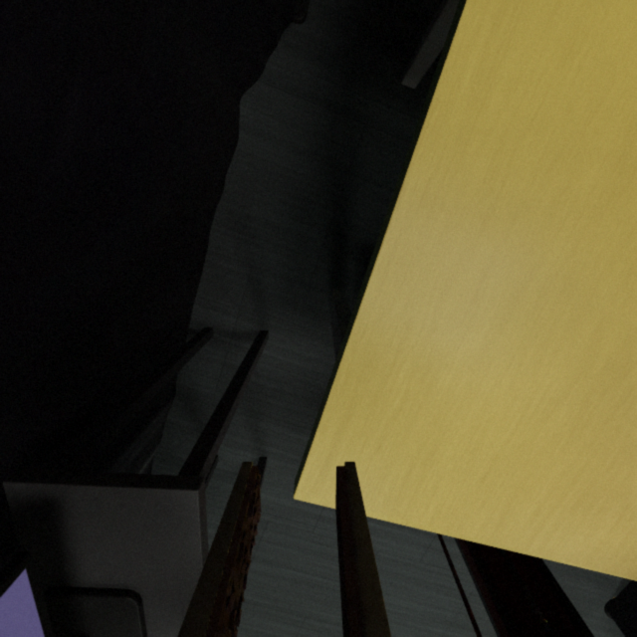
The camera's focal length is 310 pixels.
Question: What's the range from the camera to the point at [222, 109] (millimeters)? Return JSON.
Answer: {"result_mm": 759}

Question: What is the distance between the camera and the point at [311, 347] (millimeters)? Return JSON.
Answer: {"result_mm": 1095}

Question: Where along the depth axis is the point at [428, 539], counting from the camera (millimeters)? Return JSON.
Answer: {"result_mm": 1341}

Question: Need the farther of the point at [9, 446] and the point at [350, 239] from the camera. Return JSON.
Answer: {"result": "point at [350, 239]"}

Question: I'm checking: the point at [300, 240] further than 2000 mm from the camera? Return JSON.
Answer: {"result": false}

